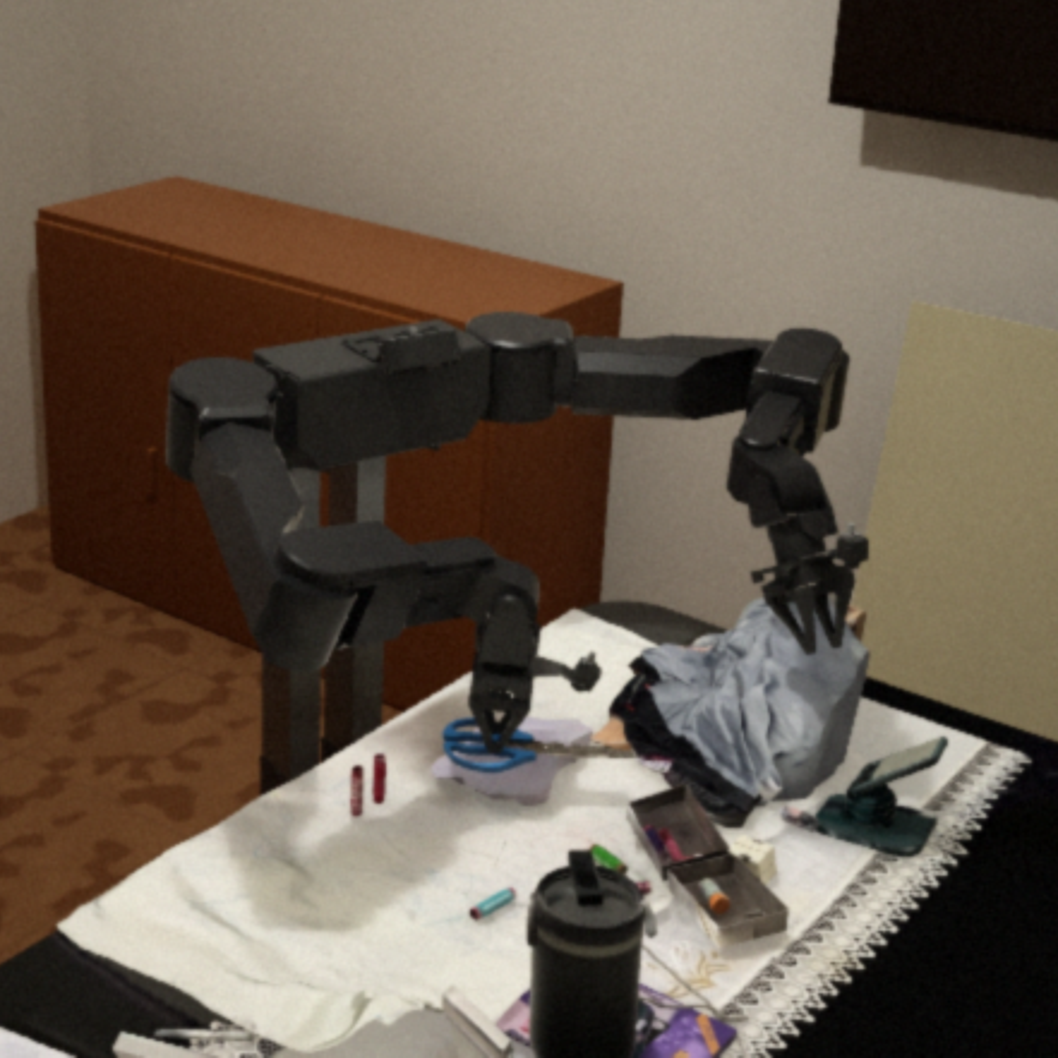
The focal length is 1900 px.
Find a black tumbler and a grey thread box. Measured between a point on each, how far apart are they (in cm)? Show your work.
Black tumbler: pixel (598, 982), depth ≈ 155.3 cm
Grey thread box: pixel (754, 903), depth ≈ 196.0 cm
Difference across the image ≈ 19.2 cm
Depth difference = 196.0 - 155.3 = 40.7 cm
Distance = √(difference across the image² + depth difference²) = √(19.2² + 40.7²) = 45.0 cm
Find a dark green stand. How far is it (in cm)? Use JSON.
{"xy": [860, 812], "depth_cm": 209.3}
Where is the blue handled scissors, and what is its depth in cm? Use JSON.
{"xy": [517, 761], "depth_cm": 208.9}
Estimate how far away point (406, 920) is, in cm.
193.3
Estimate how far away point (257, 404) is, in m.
2.071
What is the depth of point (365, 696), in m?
2.497
